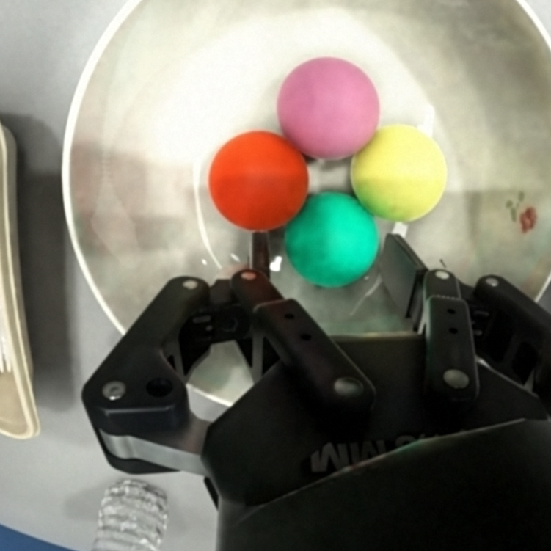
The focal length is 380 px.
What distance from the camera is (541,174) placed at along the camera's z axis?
121mm

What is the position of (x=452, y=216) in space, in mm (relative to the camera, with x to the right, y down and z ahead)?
(83, -26, 165)

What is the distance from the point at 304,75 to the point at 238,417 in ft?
0.353

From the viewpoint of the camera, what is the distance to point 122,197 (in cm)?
13.0

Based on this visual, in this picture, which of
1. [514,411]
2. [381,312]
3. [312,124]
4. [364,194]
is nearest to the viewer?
[514,411]

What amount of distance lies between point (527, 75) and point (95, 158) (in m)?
0.151

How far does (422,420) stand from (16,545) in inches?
36.82

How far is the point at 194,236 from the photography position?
0.165 metres

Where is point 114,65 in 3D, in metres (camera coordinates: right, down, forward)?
(-0.046, -0.059, 0.091)

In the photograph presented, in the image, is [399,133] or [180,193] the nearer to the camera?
[399,133]

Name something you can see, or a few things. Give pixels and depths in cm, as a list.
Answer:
- green ball (331, 228): 14.2 cm
- red ball (250, 192): 12.9 cm
- yellow ball (400, 156): 12.8 cm
- pink ball (320, 122): 11.9 cm

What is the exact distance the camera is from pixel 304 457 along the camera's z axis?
0.220ft

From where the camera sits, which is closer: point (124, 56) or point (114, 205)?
point (124, 56)

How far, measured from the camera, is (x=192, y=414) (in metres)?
0.083

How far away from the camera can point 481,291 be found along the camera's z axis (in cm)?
12.1

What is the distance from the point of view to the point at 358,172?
141mm

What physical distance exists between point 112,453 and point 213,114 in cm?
12.8

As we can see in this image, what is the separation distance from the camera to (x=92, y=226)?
4.52 inches
